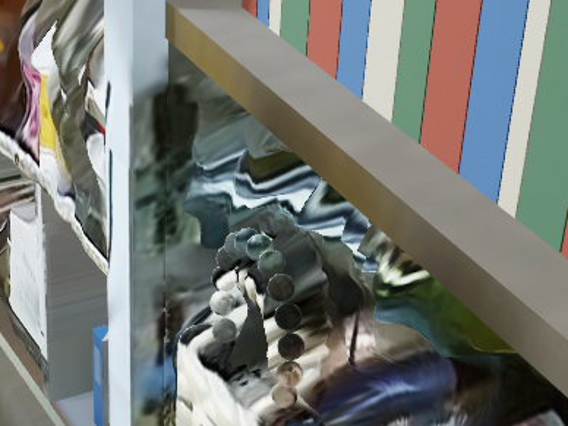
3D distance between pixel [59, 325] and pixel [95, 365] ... 0.06 metres.
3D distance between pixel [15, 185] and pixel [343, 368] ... 0.96 metres.
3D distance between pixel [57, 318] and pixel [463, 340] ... 0.80 metres.
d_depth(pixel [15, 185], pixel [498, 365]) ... 1.01 metres.
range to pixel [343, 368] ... 0.74 metres.
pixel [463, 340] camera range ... 0.60 metres.
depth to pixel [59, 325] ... 1.35 metres.
